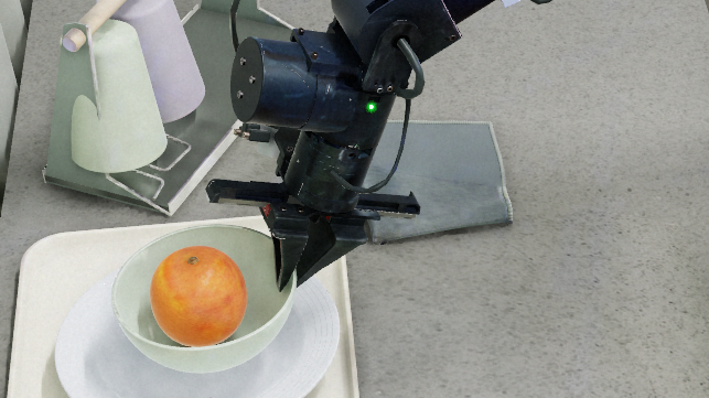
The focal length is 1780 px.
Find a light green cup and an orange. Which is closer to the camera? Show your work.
Light green cup: at (125, 133), depth ≈ 155.2 cm
Orange: at (197, 301), depth ≈ 135.1 cm
Depths: 135.1 < 155.2
Closer: orange
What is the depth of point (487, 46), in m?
1.789
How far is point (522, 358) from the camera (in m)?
1.470
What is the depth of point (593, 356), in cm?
147.3
